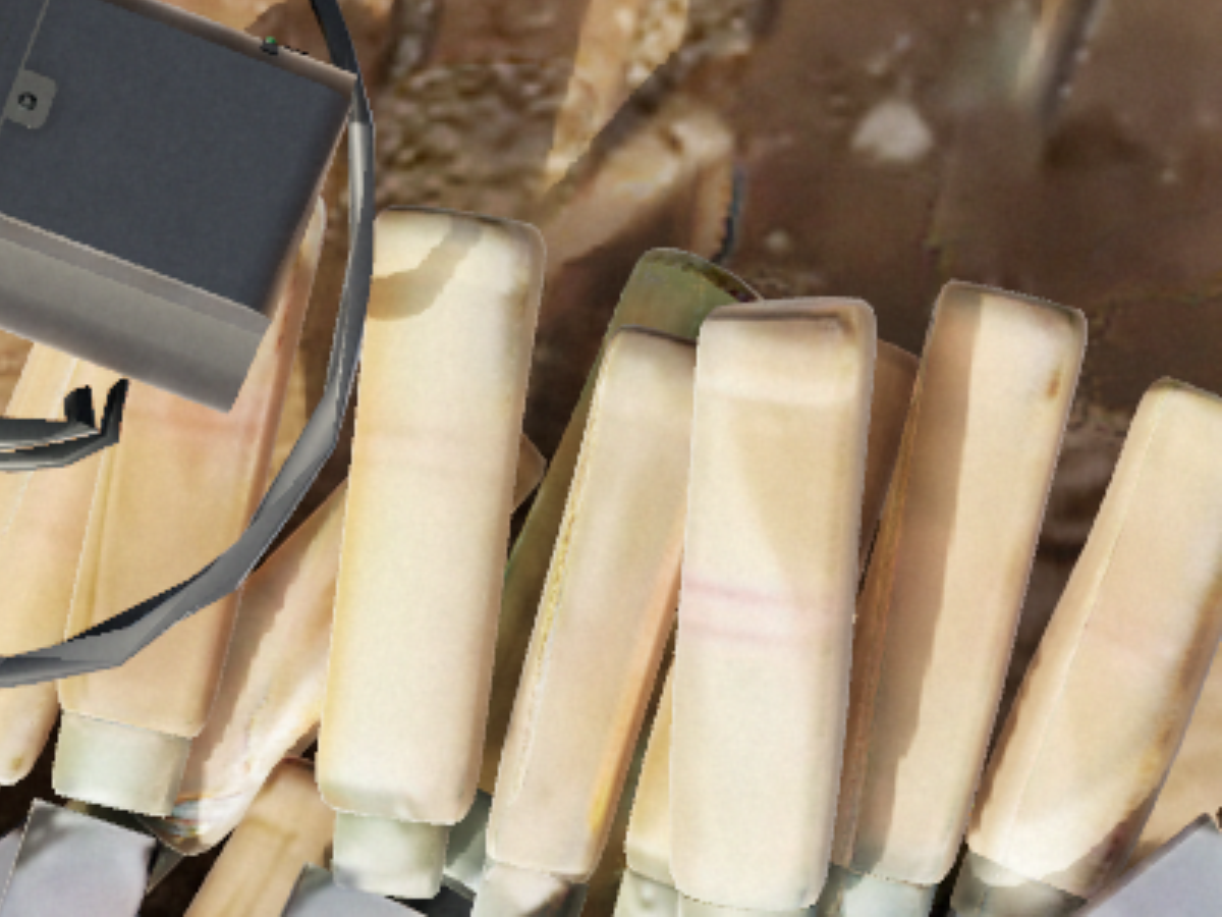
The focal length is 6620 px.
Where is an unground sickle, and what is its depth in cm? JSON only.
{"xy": [743, 707], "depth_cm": 110.7}
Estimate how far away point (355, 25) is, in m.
1.218
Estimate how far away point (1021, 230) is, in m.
1.225
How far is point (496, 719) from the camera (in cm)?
116.2
